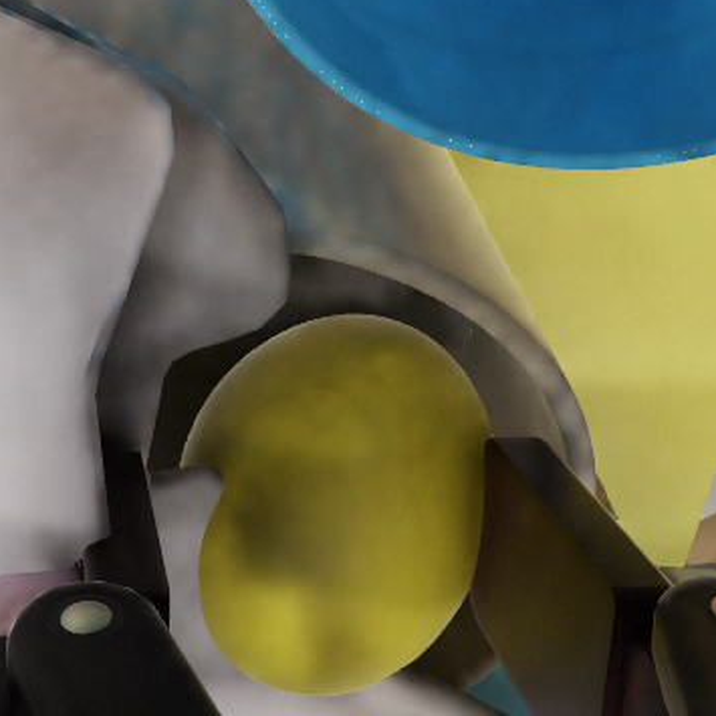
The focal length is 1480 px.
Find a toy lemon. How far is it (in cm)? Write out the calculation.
Pixel: (351, 573)
Edge pixels: (316, 319), (372, 685)
Size in the image = sqrt((372 - 316)^2 + (685 - 319)^2) = 370 px
Physical size ≈ 4.2 cm
Distance = focal length * physical size / size in the image = 1480 * 4.2 / 370 = 16.8 cm
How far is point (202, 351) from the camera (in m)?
0.19
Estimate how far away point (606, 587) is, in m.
0.13
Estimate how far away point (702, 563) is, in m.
0.37
